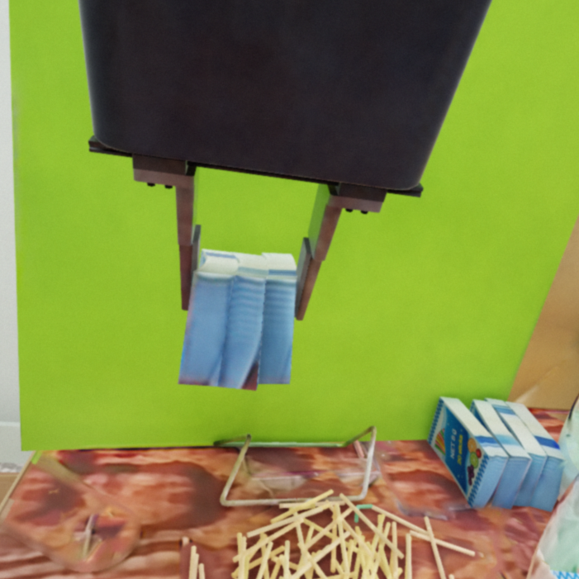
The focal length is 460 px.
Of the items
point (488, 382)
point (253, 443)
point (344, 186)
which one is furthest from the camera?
point (488, 382)

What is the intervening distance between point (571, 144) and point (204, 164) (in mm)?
422

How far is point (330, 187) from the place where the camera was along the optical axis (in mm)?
229

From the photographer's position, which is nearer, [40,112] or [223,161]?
[223,161]

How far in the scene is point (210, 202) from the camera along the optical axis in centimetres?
40.0

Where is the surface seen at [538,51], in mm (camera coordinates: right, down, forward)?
(230, -219, 422)

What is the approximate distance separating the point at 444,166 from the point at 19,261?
0.391 m

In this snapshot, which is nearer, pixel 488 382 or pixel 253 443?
pixel 253 443

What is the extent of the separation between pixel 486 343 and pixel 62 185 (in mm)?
467

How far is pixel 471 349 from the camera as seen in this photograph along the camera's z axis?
0.530 meters

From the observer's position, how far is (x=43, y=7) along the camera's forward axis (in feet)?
1.065

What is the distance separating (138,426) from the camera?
0.463 metres

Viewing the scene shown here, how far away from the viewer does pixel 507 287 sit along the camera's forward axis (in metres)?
0.509

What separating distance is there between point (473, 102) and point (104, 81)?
1.167 ft

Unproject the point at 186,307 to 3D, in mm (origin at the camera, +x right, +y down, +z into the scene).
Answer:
(-61, 11, 270)

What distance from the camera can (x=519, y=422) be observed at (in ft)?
1.682

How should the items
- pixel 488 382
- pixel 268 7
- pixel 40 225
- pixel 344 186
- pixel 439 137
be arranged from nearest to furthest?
pixel 268 7 < pixel 344 186 < pixel 40 225 < pixel 439 137 < pixel 488 382

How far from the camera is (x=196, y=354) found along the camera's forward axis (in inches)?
10.02

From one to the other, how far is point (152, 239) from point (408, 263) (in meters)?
0.253

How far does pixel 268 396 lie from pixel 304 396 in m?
0.041

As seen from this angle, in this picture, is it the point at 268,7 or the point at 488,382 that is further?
the point at 488,382

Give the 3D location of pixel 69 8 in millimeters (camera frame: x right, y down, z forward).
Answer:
(-156, -200, 329)

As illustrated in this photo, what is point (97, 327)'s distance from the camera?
41.6 centimetres
